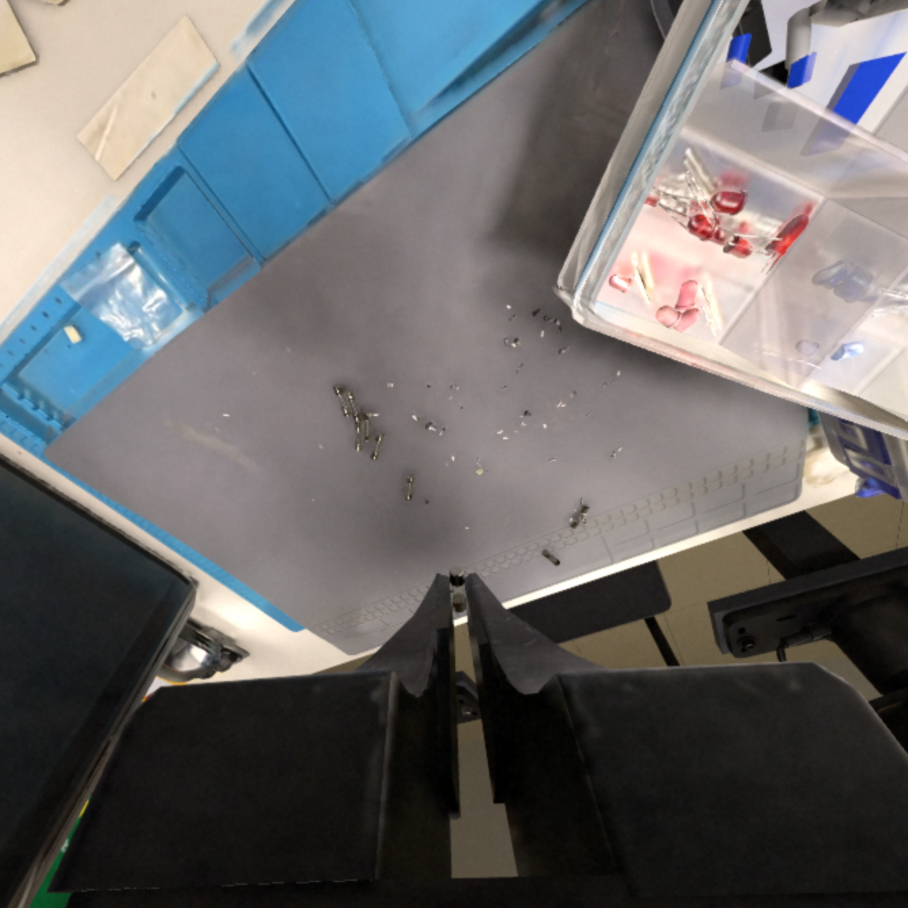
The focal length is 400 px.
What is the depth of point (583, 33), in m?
0.14
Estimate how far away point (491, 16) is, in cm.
14.5
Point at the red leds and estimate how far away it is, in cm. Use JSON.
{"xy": [736, 241], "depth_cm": 11.6}
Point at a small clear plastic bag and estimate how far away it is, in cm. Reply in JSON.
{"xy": [129, 287], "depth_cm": 19.1}
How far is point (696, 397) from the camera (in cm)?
23.1
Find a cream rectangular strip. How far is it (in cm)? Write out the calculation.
Location: (163, 75)
Edge pixels: (95, 157), (203, 39)
Size in pixels = sqrt((203 - 95)^2 + (157 - 39)^2) = 160 px
Physical size: about 6.7 cm
Depth = focal length * physical size / size in pixels = 400 * 6.7 / 160 = 16.8 cm
